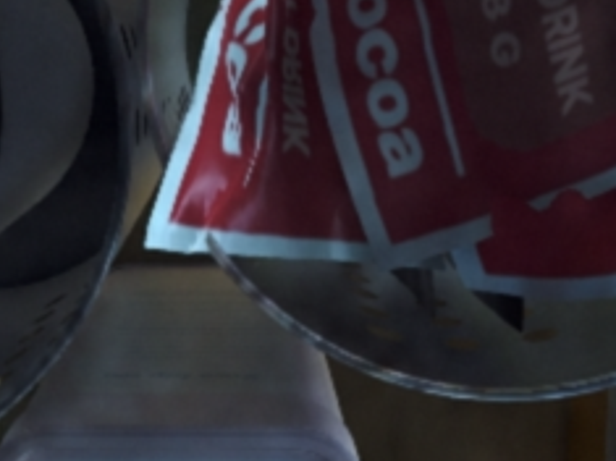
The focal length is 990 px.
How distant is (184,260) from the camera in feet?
0.971

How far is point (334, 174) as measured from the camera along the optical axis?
0.562 feet

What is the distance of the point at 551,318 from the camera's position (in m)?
0.201

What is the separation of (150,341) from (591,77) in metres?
0.111

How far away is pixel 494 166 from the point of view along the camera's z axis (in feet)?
0.556

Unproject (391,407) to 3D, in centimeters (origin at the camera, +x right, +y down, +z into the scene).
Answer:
(2.5, 5.3, 30.9)

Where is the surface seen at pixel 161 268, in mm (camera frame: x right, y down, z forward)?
(-43, 11, 292)

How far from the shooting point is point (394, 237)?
174 millimetres

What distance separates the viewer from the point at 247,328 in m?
0.232

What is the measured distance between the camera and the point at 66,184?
0.943ft

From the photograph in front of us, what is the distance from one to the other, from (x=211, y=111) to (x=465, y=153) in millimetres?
46

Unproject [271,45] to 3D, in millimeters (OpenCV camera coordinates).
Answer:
(-6, -32, 168)

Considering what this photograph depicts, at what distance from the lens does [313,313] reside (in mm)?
182

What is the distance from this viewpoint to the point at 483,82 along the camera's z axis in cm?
16.5

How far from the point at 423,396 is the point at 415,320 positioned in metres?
0.108
